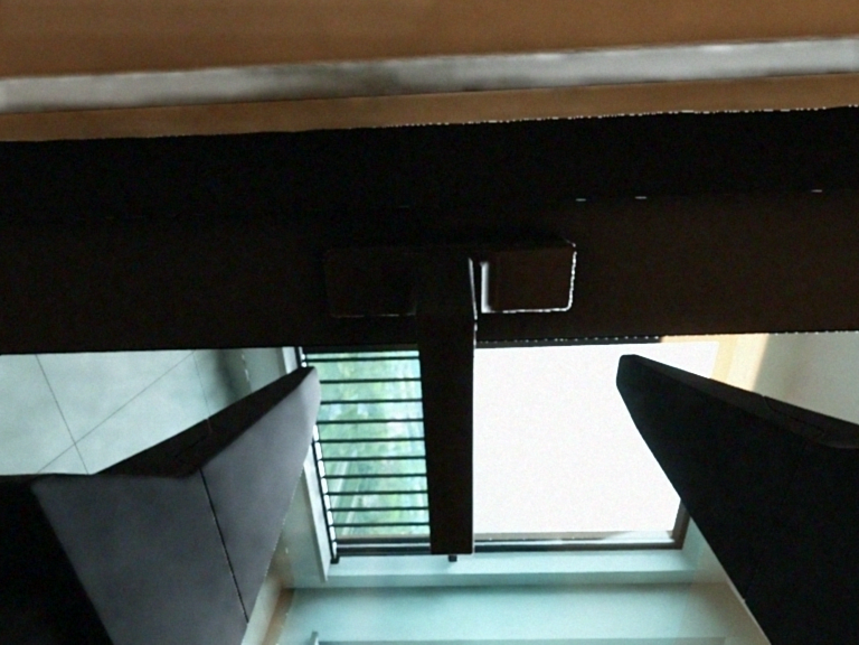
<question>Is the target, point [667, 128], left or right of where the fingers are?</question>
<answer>right</answer>
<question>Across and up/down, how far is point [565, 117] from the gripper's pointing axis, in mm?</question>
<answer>45 to the right, 73 up</answer>
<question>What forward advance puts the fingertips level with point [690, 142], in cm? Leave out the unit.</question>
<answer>7.7</answer>
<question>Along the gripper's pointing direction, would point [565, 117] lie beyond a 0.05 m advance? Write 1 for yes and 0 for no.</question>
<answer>1</answer>
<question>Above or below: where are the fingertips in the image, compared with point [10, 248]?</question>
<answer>below</answer>
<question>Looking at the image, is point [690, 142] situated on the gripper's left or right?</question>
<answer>right</answer>
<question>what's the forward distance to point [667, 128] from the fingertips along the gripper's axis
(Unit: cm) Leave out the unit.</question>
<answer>7.7</answer>
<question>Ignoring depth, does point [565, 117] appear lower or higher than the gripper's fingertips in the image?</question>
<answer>higher</answer>
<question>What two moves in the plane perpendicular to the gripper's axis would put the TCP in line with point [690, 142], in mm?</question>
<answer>98 to the right, 64 up</answer>
